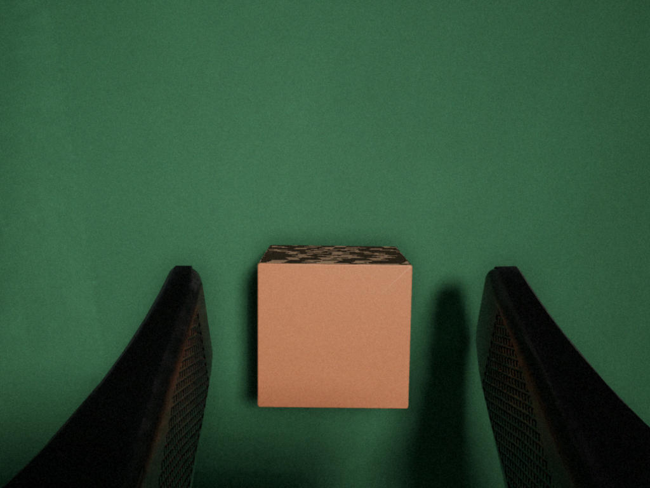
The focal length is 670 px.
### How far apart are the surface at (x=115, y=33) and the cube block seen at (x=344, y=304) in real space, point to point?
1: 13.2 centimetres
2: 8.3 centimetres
2

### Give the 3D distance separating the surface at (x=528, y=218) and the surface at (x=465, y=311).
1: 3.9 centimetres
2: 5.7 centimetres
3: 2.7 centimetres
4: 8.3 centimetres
3

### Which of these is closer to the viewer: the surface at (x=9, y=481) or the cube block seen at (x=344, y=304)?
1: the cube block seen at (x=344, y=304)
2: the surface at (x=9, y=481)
2

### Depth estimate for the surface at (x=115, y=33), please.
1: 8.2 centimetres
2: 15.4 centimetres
2

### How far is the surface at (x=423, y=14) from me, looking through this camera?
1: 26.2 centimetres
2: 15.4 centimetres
2

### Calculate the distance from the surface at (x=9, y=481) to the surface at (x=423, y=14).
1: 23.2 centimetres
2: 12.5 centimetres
2

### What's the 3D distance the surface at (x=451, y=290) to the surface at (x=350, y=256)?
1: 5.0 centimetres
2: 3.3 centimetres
2

